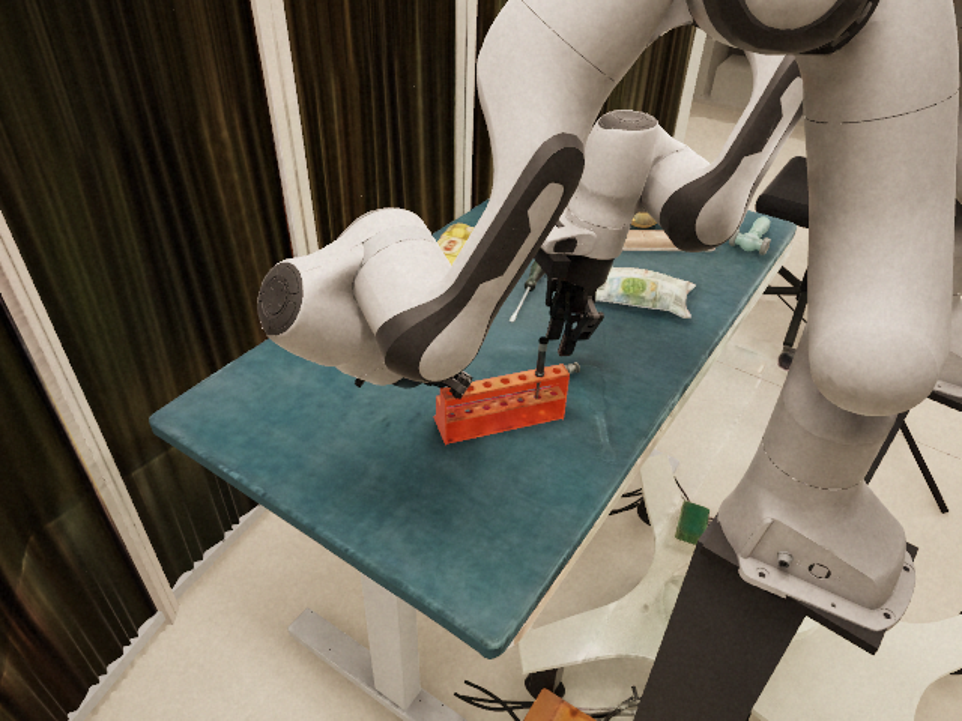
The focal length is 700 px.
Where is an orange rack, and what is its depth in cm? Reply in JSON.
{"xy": [531, 407], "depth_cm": 103.6}
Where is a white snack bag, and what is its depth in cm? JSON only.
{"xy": [669, 290], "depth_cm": 124.0}
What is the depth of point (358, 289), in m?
0.650
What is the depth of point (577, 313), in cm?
100.1
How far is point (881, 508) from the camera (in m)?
0.787
